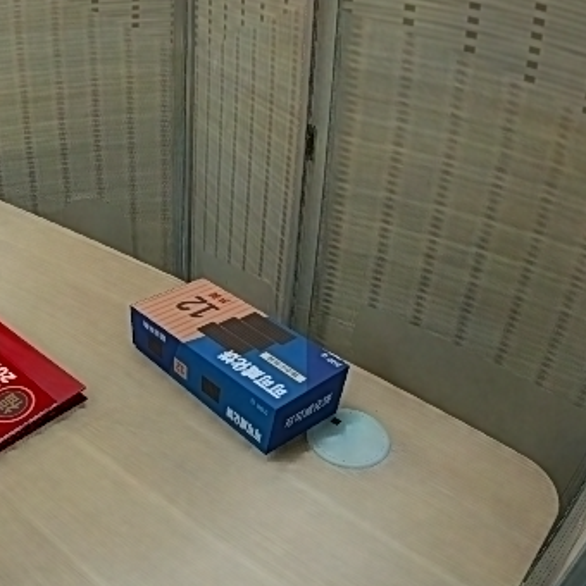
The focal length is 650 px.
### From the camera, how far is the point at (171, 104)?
120.3cm

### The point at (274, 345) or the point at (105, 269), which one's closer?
the point at (274, 345)

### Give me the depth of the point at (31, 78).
107.8cm

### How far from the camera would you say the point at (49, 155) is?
116.2cm

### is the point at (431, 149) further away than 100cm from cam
no

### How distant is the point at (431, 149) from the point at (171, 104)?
61.2cm

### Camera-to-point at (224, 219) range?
113.2cm

